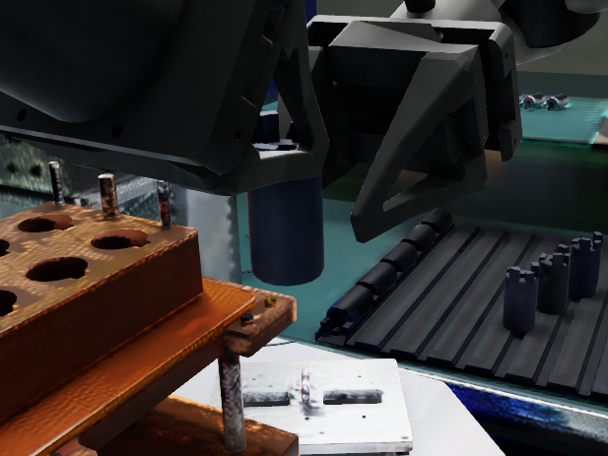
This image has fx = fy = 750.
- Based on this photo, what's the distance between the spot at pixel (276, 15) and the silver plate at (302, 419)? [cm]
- The distance is about 37.4 cm.
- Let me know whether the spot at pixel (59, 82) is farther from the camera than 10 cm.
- yep
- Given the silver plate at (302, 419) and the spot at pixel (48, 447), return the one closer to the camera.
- It looks like the spot at pixel (48, 447) is nearer.
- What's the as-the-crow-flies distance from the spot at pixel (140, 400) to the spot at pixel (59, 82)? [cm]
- Estimated: 19.8 cm.
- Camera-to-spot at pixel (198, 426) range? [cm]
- It's about 46.7 cm away.
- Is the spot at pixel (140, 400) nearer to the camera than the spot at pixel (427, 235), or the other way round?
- The spot at pixel (140, 400) is in front.
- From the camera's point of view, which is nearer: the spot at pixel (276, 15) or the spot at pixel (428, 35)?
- Looks like the spot at pixel (276, 15).
